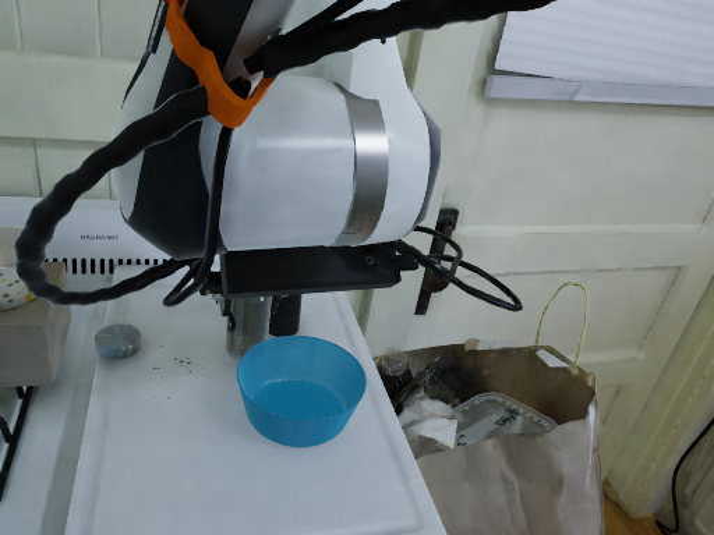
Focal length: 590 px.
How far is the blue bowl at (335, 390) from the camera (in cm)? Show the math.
Real size ≈ 11.7 cm
Edges: (239, 391), (365, 391)
Size in pixels = 365 - 239 = 126 px
Distance = focal length * real size / size in pixels = 590 * 11.7 / 126 = 54.8 cm
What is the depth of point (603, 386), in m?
1.555
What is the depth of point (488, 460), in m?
0.708
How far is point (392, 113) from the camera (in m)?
0.316
